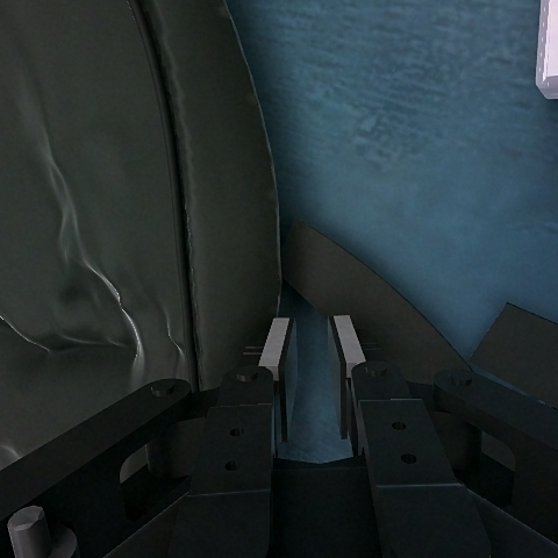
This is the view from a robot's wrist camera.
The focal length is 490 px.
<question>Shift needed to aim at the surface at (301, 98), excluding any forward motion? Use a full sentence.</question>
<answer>Depth aside, aligning with the surface at (301, 98) needs a move of 0.1 in to the left and 3.1 in up.</answer>
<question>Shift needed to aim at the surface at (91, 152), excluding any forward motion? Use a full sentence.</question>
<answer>Depth aside, aligning with the surface at (91, 152) needs a move of 2.8 in to the left and 2.4 in up.</answer>
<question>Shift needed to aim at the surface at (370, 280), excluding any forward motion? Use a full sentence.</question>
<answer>Depth aside, aligning with the surface at (370, 280) needs a move of 0.8 in to the right and 0.8 in up.</answer>
